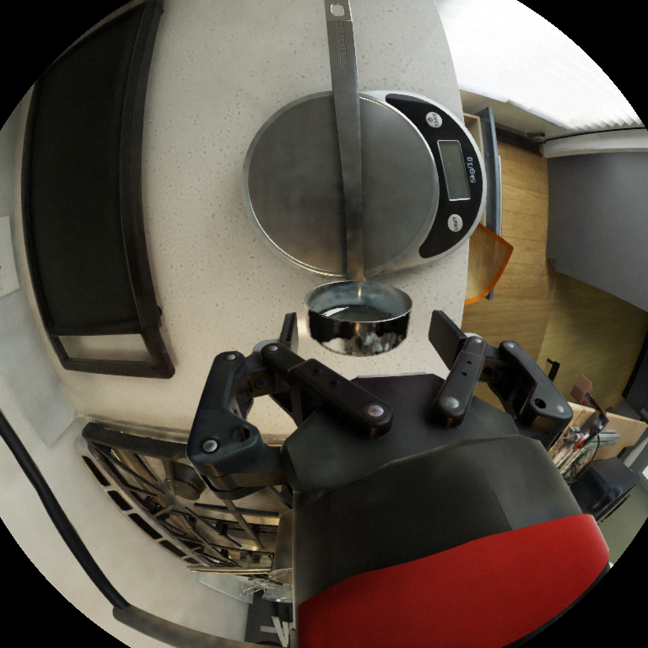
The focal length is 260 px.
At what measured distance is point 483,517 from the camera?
1.03 inches

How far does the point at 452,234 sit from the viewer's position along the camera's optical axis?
19.0 centimetres

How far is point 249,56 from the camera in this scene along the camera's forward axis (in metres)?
0.140

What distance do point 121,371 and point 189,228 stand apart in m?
0.195

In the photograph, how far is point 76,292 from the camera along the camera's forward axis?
206mm

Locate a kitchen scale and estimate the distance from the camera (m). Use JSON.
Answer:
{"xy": [401, 179], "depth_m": 0.158}

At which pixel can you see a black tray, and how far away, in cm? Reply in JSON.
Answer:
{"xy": [79, 191], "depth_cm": 16.2}

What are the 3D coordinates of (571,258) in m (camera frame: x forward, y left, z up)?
(0.866, -1.263, 0.333)

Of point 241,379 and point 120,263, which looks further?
point 120,263

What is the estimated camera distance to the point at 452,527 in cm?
2.7

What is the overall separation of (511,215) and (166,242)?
4.708ft

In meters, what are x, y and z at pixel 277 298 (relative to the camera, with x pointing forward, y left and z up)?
(0.236, 0.043, 0.024)

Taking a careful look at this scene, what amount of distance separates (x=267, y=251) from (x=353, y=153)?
112 millimetres

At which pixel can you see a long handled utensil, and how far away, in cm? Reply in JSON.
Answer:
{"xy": [336, 316], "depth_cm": 18.6}

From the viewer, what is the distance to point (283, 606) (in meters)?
0.792

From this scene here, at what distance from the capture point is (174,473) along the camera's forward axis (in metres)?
0.352

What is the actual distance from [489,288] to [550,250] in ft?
2.662

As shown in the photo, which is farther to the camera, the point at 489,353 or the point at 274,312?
the point at 274,312

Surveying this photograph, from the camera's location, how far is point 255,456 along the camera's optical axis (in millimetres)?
69

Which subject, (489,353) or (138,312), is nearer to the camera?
(489,353)
